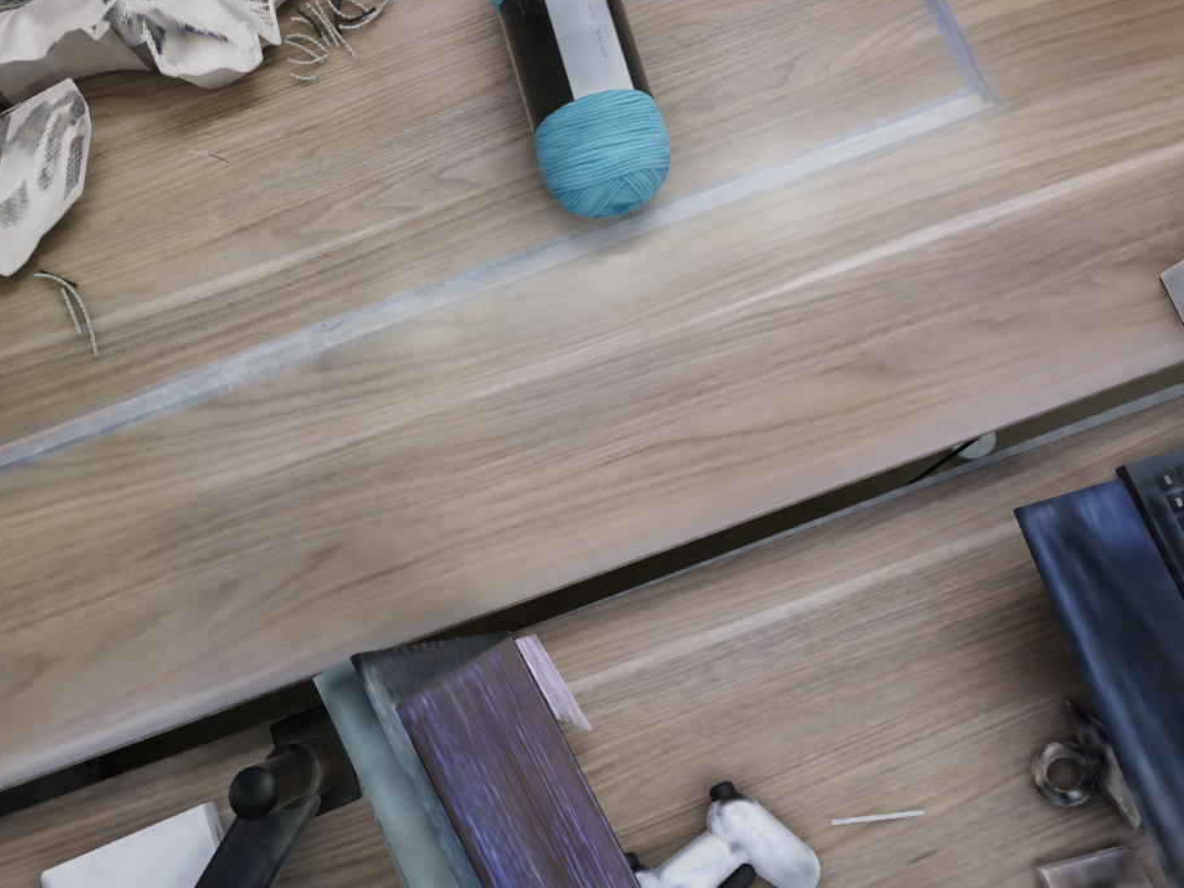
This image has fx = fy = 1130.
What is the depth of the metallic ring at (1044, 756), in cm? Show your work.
Physical size ≈ 5.1 cm
Edges: (1041, 796), (1085, 751)
Apparent size = √((1085 - 1041)² + (796 - 751)²) = 63 px
Depth = focal length · physical size / apparent size = 1130 · 5.1 / 63 = 91.5 cm
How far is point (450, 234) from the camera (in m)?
0.980
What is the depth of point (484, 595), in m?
0.904
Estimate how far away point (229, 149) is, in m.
1.009
